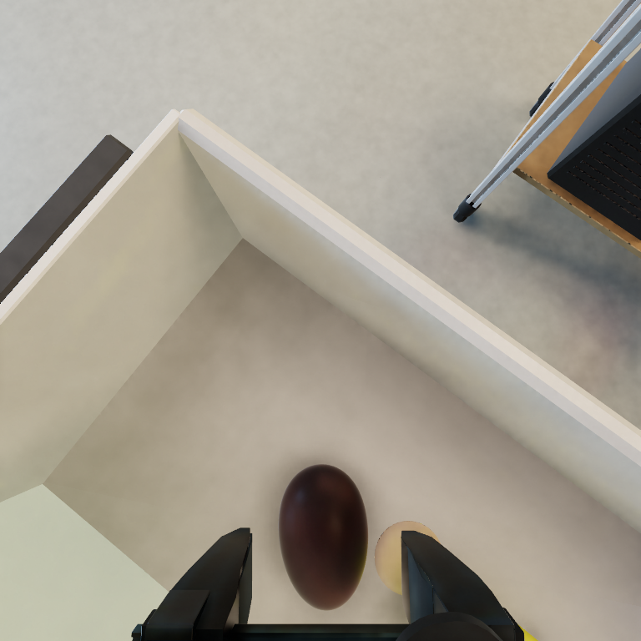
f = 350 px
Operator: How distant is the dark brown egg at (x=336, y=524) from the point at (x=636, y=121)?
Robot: About 477 mm.
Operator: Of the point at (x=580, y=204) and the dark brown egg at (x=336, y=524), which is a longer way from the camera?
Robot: The point at (x=580, y=204).
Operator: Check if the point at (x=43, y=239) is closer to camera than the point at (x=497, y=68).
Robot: Yep.
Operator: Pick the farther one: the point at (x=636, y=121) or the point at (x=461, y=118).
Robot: The point at (x=461, y=118).
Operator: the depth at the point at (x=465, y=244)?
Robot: About 656 mm.
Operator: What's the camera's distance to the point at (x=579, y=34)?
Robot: About 711 mm.
